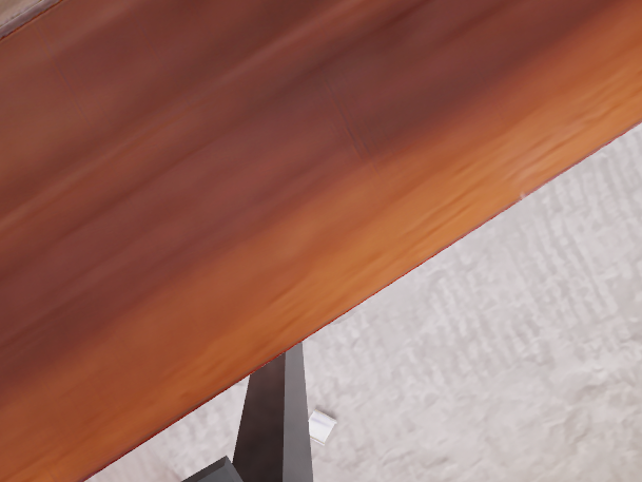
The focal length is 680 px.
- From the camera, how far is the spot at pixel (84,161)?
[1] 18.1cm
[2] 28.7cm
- [2]
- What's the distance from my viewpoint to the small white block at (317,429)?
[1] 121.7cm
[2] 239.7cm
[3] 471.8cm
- [1]
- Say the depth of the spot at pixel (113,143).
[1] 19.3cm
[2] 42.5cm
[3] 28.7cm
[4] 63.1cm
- [3]
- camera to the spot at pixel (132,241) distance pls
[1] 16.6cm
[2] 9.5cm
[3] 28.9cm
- [3]
